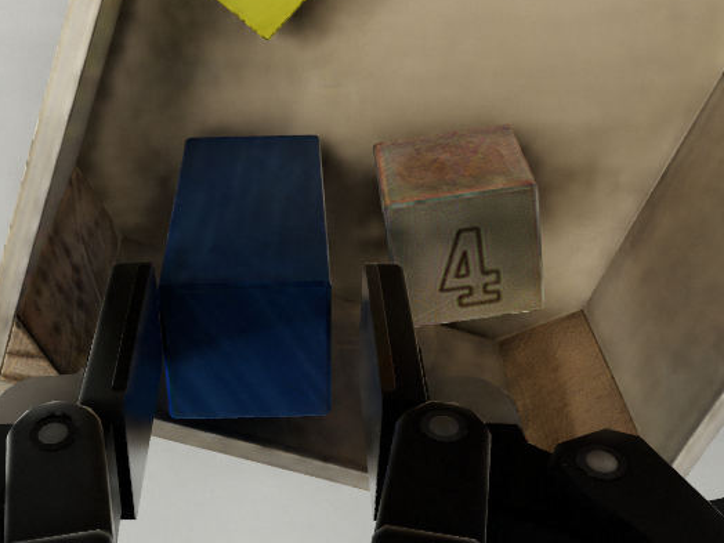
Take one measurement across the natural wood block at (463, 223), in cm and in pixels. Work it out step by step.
Physical size ≈ 3.9 cm
Opposite edges: (450, 132), (477, 318)
Apparent size = √((477 - 450)² + (318 - 132)²) = 188 px
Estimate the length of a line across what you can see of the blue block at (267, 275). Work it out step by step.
Physical size ≈ 2.8 cm
Opposite edges: (159, 278), (330, 274)
Apparent size = √((330 - 159)² + (278 - 274)²) = 171 px
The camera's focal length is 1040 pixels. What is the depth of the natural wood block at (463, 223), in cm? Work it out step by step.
Distance = focal length · physical size / apparent size = 1040 · 3.9 / 188 = 21.6 cm
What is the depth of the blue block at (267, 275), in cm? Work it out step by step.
Distance = focal length · physical size / apparent size = 1040 · 2.8 / 171 = 17.0 cm
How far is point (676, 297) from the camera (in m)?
0.21
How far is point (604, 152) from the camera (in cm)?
22.3
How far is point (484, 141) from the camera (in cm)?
21.3
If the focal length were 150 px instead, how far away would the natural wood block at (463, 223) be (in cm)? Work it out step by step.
Distance = focal length · physical size / apparent size = 150 · 3.9 / 188 = 3.1 cm
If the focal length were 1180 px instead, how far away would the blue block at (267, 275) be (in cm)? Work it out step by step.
Distance = focal length · physical size / apparent size = 1180 · 2.8 / 171 = 19.3 cm
